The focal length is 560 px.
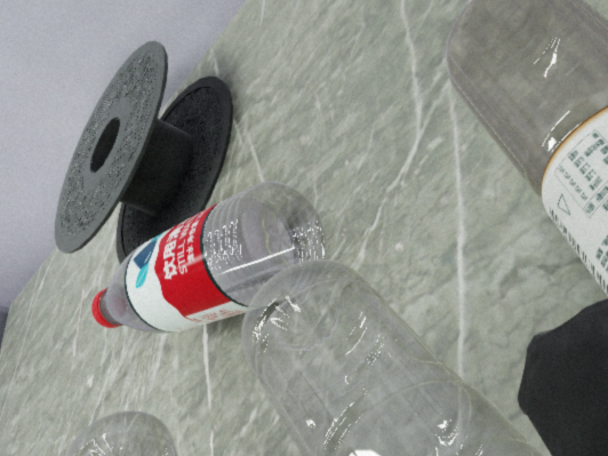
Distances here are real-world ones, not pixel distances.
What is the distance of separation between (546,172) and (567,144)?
0.011 m

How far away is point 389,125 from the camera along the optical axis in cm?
31.1

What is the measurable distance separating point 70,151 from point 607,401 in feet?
2.226

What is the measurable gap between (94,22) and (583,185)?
1.703 ft

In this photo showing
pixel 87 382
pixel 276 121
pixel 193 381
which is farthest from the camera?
pixel 87 382

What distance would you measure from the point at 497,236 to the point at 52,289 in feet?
2.000

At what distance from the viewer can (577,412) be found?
73mm

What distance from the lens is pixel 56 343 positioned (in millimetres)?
607

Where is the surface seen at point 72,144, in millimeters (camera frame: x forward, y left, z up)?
(652, 272, 98)

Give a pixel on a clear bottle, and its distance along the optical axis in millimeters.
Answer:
(158, 292), 326 millimeters

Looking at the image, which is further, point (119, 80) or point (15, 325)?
point (15, 325)

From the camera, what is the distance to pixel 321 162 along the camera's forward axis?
34.7 cm

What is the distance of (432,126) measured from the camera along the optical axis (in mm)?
285

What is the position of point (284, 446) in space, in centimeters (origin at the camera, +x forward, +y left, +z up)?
(28.4, 1.0, -11.0)

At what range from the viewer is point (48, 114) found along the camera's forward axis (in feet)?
2.031

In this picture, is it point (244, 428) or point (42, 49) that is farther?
point (42, 49)

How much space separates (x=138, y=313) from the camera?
35.0 cm

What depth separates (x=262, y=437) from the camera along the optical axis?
0.980ft

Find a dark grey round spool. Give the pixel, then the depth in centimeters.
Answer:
(178, 173), 48.8 centimeters
